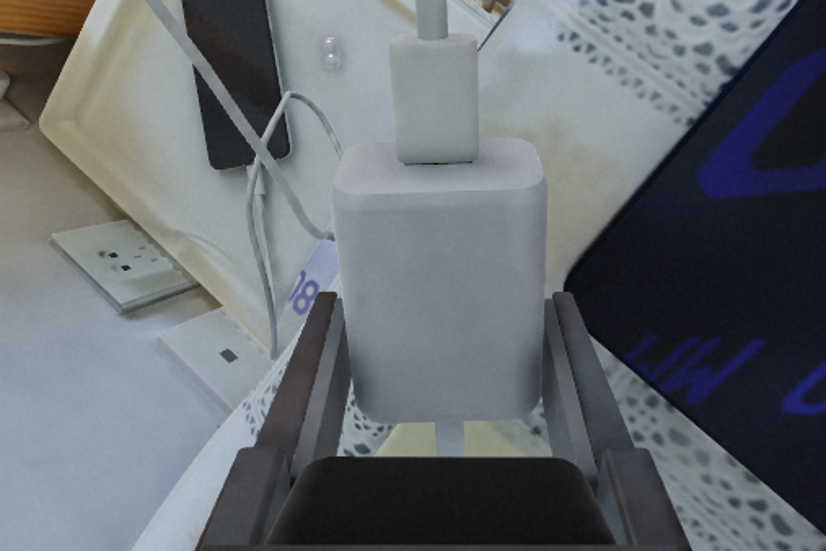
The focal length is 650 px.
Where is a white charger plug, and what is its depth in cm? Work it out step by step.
Position in the image: (452, 279)
Opposite edges: (342, 301), (543, 294)
Apparent size = sqrt((543 - 342)^2 + (301 - 294)^2) = 201 px
Real size ≈ 3.8 cm
Distance = focal length * real size / apparent size = 650 * 3.8 / 201 = 12.3 cm
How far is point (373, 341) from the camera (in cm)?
12.4
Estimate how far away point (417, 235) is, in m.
0.114
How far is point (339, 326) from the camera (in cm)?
13.3
